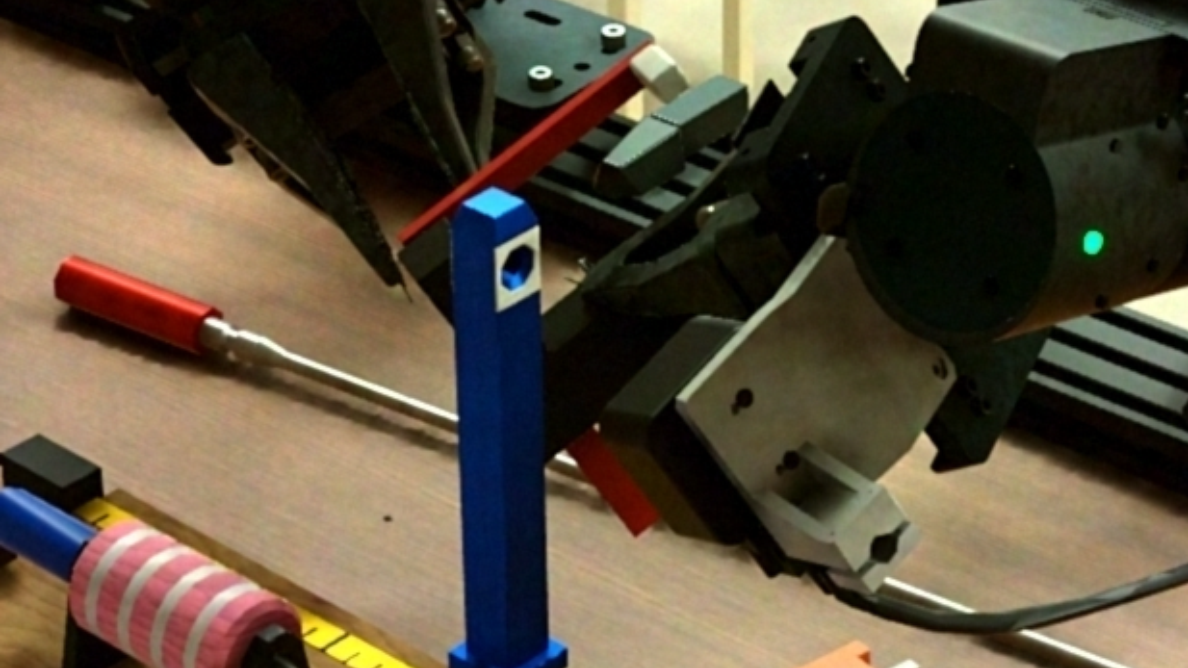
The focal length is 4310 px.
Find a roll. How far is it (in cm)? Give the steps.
Position in the image: (164, 586)
Edges: (150, 667), (211, 561)
Size in the image = √((211 − 150)² + (667 − 561)²) = 122 px
Actual size ≈ 3.0 cm
Depth = focal length × actual size ÷ size in the image = 4310 × 3.0 ÷ 122 = 106.0 cm
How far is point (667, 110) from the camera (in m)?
1.514
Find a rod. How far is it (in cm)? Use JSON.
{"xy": [118, 303], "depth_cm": 144.5}
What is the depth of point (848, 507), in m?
1.015
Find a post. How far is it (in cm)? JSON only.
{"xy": [497, 334], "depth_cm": 94.7}
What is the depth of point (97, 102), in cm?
159.4
